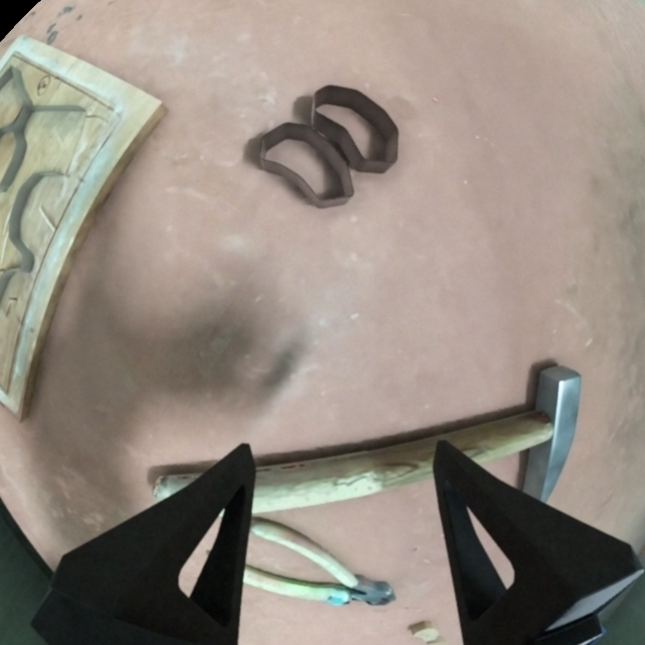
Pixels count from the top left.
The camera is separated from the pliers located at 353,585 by 213 millimetres.
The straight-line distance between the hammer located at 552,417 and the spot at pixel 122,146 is 332 millimetres.
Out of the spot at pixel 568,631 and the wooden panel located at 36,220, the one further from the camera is the wooden panel located at 36,220.
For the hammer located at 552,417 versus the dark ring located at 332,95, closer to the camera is the dark ring.
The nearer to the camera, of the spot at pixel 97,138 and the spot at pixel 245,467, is the spot at pixel 245,467.
